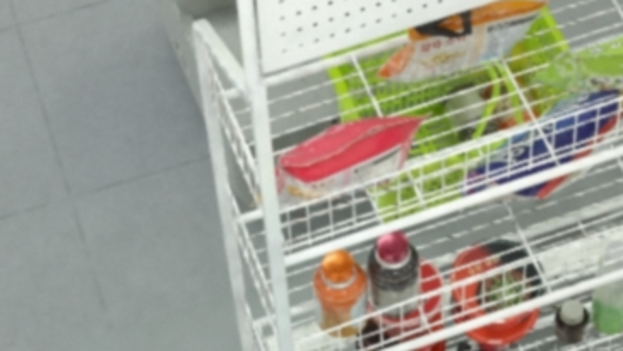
Please compare point (584,100) and point (538,211) and say which is nearer to the camera.
A. point (584,100) B. point (538,211)
-> A
From the camera, how far is the orange snack bag at (512,17)?
A. 3.76m B. 2.29m
-> B
Measure how far point (83,74) and point (418,12) are from each other.
A. 1.69m B. 3.50m
-> A
So which is further, point (83,74) or point (351,237)?
A. point (351,237) B. point (83,74)
-> B
What distance separates the green snack bag at (577,62) from the camera?
A. 0.74m B. 3.87m C. 1.29m D. 2.24m
-> D
From the camera, how far is point (408,53)?
A. 5.90m B. 3.71m C. 2.33m
-> C
How far back from the lens is point (350,321)?
A. 2.53m B. 1.51m
-> A
How far is point (418,12) from me, looking through this camera?
A. 2.04m B. 3.08m
-> A
